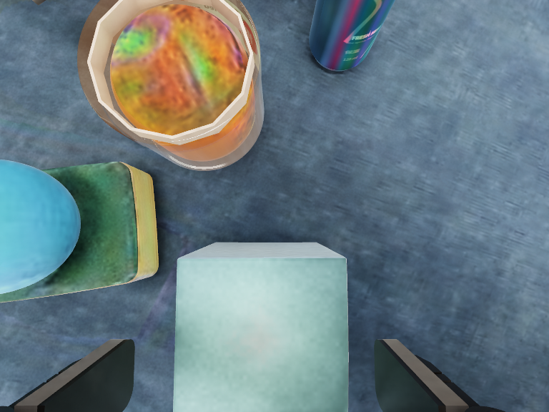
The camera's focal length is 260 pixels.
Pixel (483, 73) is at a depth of 7.4 inches.
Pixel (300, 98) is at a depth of 7.4 inches.
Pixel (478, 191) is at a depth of 7.2 inches.
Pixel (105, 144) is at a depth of 7.3 inches.
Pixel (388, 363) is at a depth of 3.2 inches.
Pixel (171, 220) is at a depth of 7.1 inches.
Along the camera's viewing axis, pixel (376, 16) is 5.4 inches out.
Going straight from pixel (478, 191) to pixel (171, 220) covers 8.4 inches.
